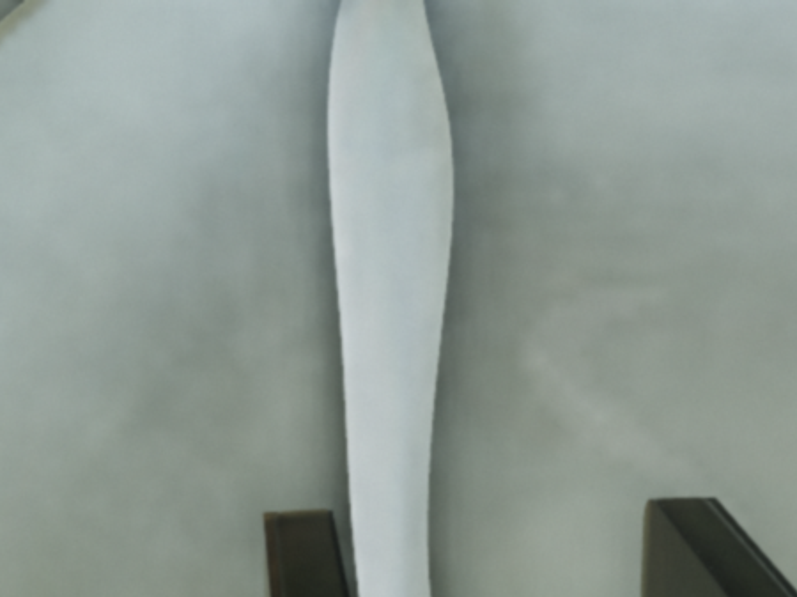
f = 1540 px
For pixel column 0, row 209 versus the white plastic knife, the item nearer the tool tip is the white plastic knife.
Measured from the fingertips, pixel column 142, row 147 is 6 cm away.
